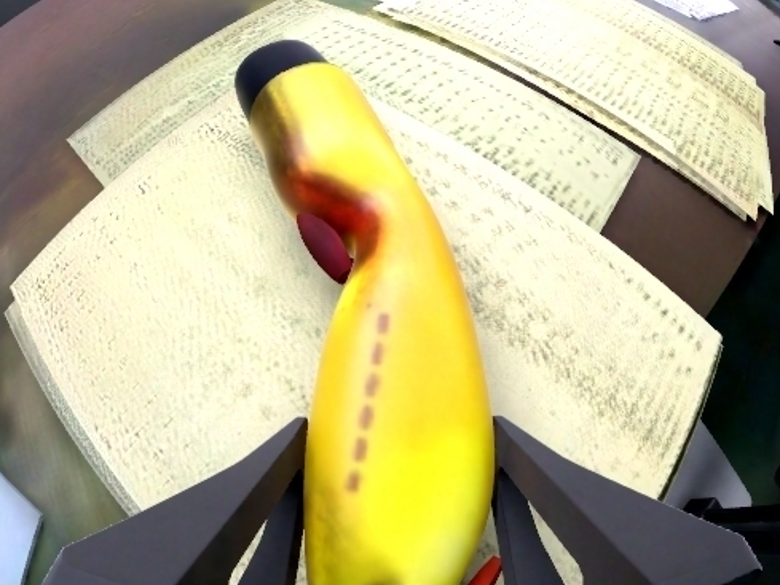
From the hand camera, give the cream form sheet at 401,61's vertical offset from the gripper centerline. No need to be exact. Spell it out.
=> Up by twelve centimetres
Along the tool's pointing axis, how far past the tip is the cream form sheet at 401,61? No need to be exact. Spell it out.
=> Sixteen centimetres
